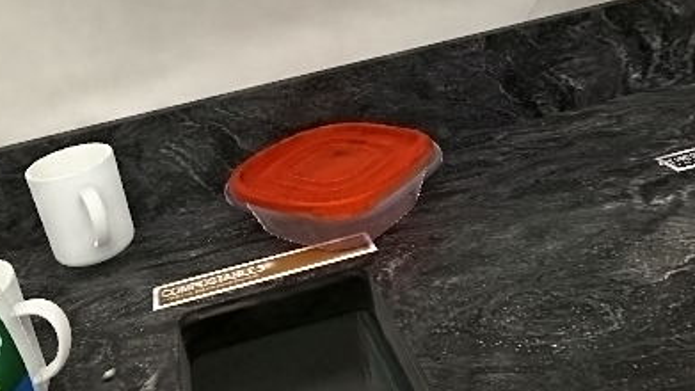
The width of the white mug @ (84, 205) is 0.074 m.
The white mug @ (84, 205) lies at roughly 0.604 m from the camera.
